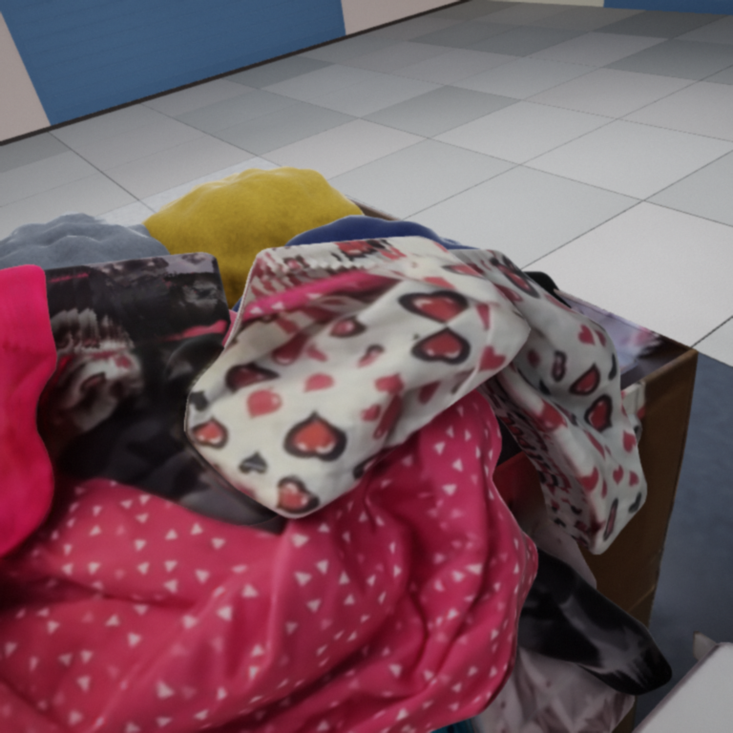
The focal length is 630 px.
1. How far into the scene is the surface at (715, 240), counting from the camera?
1.870 metres
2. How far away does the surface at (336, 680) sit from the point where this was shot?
0.262 metres
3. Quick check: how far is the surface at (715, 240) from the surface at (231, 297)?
1.772 metres
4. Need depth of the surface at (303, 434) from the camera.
0.241 metres
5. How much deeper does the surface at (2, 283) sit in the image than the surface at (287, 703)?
0.087 metres
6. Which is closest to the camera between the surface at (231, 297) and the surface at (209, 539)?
the surface at (209, 539)
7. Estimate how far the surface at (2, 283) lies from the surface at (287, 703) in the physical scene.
0.260 metres
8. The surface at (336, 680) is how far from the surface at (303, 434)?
0.106 metres
